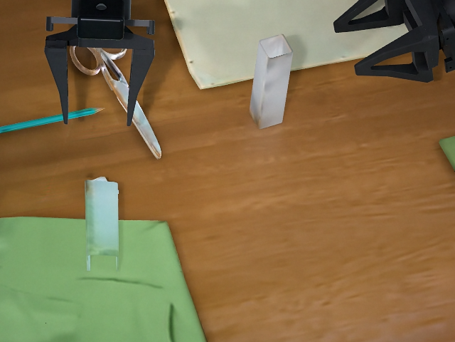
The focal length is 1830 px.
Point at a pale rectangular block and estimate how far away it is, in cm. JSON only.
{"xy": [100, 216], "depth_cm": 174.1}
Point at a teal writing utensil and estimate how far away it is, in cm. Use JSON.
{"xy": [15, 127], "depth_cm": 184.2}
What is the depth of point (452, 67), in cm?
183.5
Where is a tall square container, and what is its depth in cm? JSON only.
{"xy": [274, 60], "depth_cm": 179.7}
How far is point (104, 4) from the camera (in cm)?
166.2
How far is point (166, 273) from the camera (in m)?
1.736
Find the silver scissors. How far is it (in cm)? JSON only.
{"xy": [117, 88], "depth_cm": 188.4}
